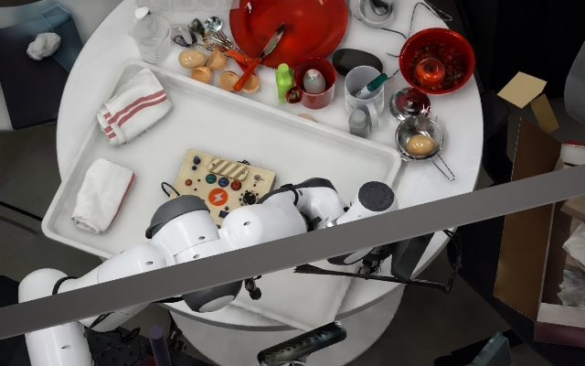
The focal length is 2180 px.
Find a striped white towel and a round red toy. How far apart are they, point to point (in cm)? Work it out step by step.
Striped white towel: at (132, 99), depth ≈ 463.3 cm
Round red toy: at (429, 77), depth ≈ 464.1 cm
Difference in the image plane ≈ 63.3 cm
Depth difference = 464.1 − 463.3 = 0.8 cm
Distance = √(difference in the image plane² + depth difference²) = √(63.3² + 0.8²) = 63.3 cm
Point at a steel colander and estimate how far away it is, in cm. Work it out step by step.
Location: (419, 126)
Edge pixels: (396, 143), (441, 130)
Span in pixels = √((441 − 396)² + (143 − 130)²) = 47 px
Actual span ≈ 9.8 cm
Distance = focal length × actual span ÷ span in pixels = 2180 × 9.8 ÷ 47 = 454.6 cm
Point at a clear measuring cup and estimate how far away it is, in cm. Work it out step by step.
Location: (148, 34)
Edge pixels: (138, 47), (177, 23)
Span in pixels = √((177 − 138)² + (47 − 23)²) = 46 px
Actual span ≈ 9.8 cm
Distance = focal length × actual span ÷ span in pixels = 2180 × 9.8 ÷ 46 = 464.4 cm
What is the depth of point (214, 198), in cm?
455.8
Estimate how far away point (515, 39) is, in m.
5.206
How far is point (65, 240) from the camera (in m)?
4.535
